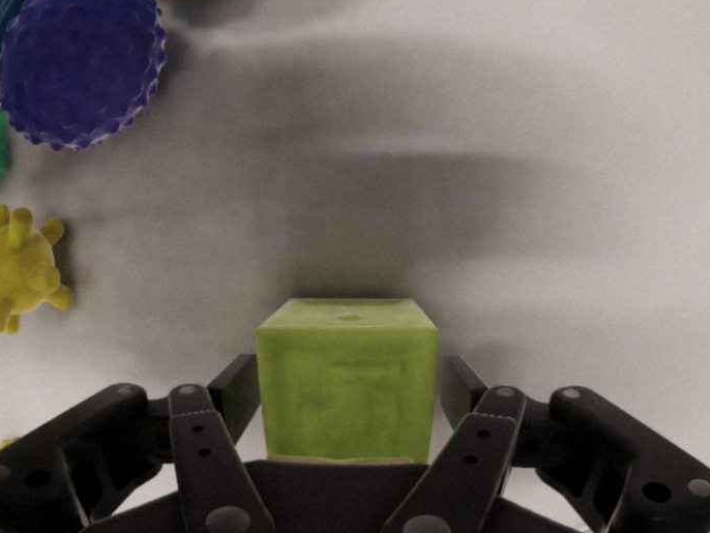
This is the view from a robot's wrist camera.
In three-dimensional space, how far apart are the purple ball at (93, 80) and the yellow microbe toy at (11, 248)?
About 94 mm.

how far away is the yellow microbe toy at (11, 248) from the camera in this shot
About 107 mm.

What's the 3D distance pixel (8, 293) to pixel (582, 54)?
About 325 mm.

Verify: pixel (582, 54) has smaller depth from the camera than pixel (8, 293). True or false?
False.

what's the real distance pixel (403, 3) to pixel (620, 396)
About 252 mm.

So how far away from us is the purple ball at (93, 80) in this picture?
About 87 mm.

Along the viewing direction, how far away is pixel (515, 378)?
About 153 mm.

